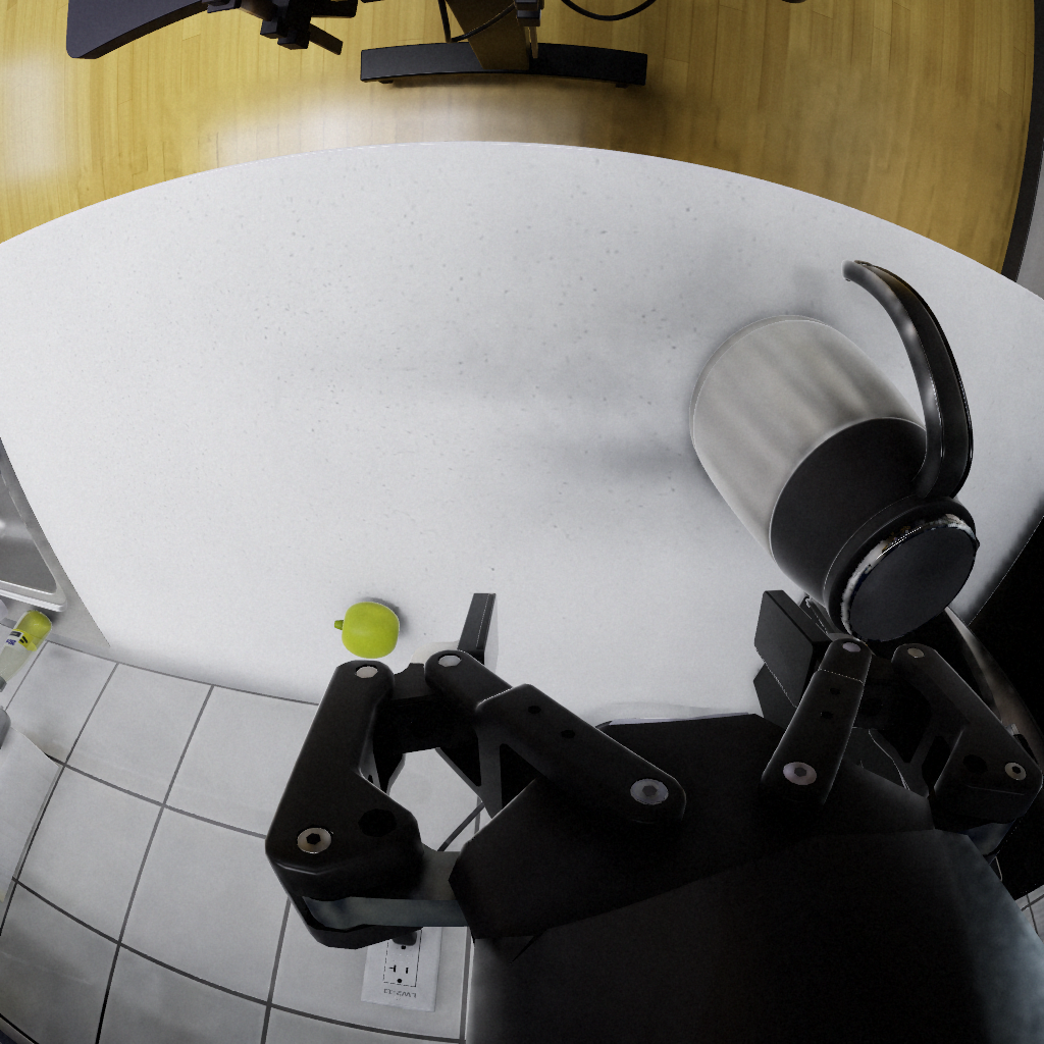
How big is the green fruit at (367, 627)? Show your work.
Real size ≈ 6.0 cm
Edge pixels: (348, 607), (390, 652)
Apparent size = √((390 - 348)² + (652 - 607)²) = 62 px
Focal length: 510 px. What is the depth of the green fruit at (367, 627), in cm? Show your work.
Depth = focal length · real size / apparent size = 510 · 6.0 / 62 = 49.4 cm
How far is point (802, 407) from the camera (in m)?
0.243
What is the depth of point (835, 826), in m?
0.061
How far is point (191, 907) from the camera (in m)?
0.379
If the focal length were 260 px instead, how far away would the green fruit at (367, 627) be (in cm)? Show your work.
Depth = focal length · real size / apparent size = 260 · 6.0 / 62 = 25.2 cm
